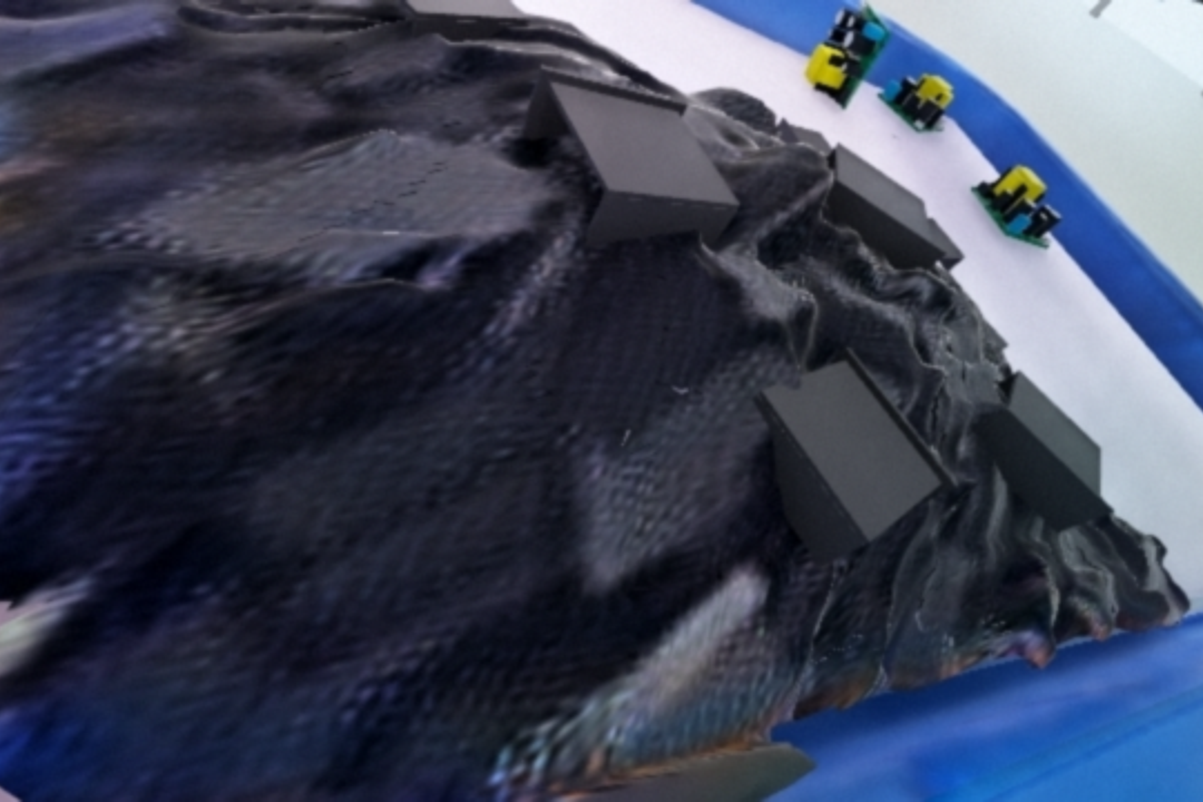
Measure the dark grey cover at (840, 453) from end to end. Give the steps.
Actual size ≈ 1.9 cm
Edges: (800, 390), (888, 526)
Size in the image = √((888 − 800)² + (526 − 390)²) = 162 px
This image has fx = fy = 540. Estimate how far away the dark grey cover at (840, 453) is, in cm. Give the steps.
Depth = focal length × actual size / size in the image = 540 × 1.9 / 162 = 6.3 cm
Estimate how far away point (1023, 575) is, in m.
0.093
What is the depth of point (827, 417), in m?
0.068
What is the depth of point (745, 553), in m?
0.065
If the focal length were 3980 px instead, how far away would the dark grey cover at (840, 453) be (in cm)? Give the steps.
Depth = focal length × actual size / size in the image = 3980 × 1.9 / 162 = 46.7 cm
